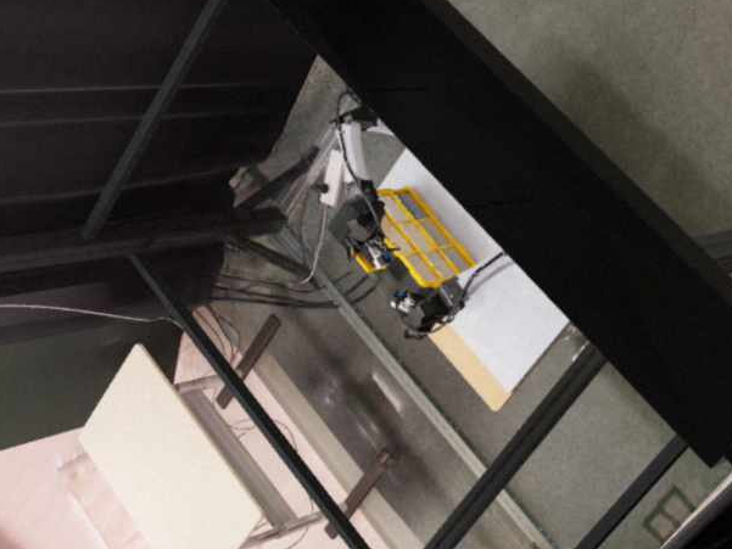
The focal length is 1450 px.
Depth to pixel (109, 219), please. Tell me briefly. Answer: 5.48 meters or so.
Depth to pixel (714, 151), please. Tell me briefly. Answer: 4.70 meters or so.
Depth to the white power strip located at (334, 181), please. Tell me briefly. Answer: 5.71 meters or so.
